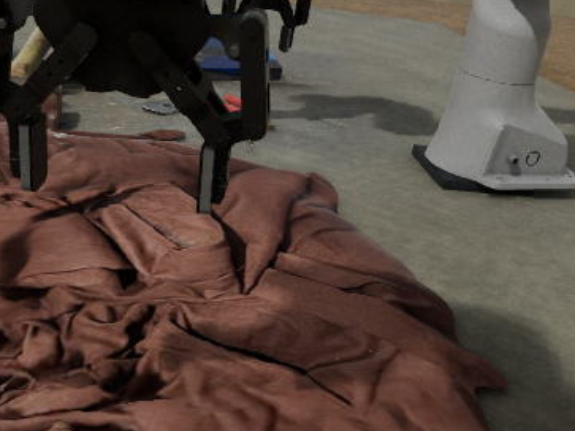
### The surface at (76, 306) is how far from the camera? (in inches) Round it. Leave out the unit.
24

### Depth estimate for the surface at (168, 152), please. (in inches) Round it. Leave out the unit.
36

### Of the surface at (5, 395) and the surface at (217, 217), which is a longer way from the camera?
surface at (217, 217)

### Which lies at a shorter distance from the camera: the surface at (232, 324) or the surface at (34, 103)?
surface at (34, 103)

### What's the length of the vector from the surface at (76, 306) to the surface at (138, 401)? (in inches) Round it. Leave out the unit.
5

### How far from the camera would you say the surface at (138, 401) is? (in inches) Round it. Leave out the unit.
20

